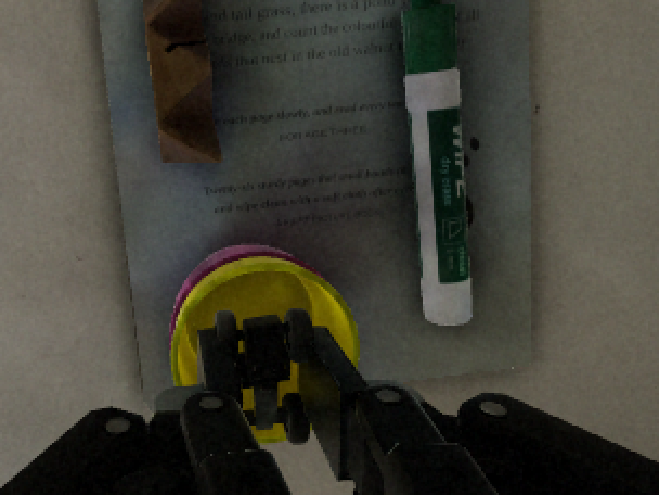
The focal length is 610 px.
depth check: the spot at column 233, row 339 vs the spot at column 601, row 376, which is farther
Answer:
The spot at column 601, row 376
depth check: the spot at column 92, row 489 vs the green marker located at column 428, row 168, which is farther
Answer:
The green marker located at column 428, row 168
depth check: the spot at column 363, row 222 vs the spot at column 393, row 417, which is farther
Answer:
The spot at column 363, row 222
How long would a straight line from the green marker located at column 428, row 168 to the spot at column 92, row 489 be in centimeters?
Answer:
16.6cm
Q: distance between the spot at column 601, row 376 and the spot at column 534, row 129 in centimeters?
Answer:
11.7cm
What is the true 3D distance from the spot at column 233, row 339 to the spot at column 363, row 222 in centimeters?
Answer:
10.2cm
Distance from camera to the spot at column 534, row 129: does it exceed 38cm? (yes/no)
Answer:
No
